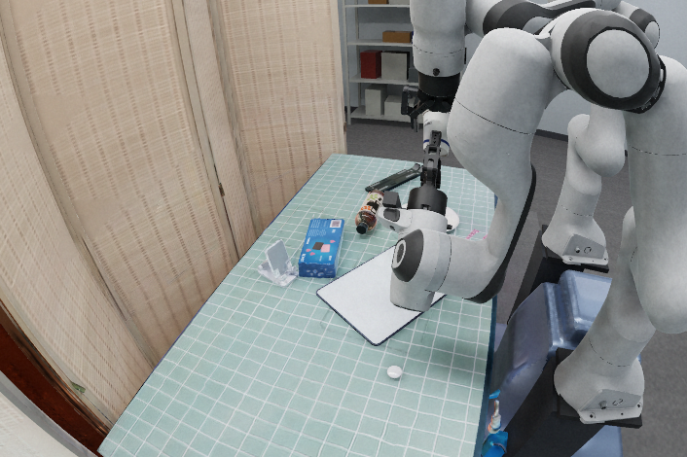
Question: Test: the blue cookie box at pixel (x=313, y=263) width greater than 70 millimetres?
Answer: yes

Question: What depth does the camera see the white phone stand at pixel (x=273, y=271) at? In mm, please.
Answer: about 907 millimetres

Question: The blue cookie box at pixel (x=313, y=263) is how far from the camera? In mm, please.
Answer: about 912 millimetres

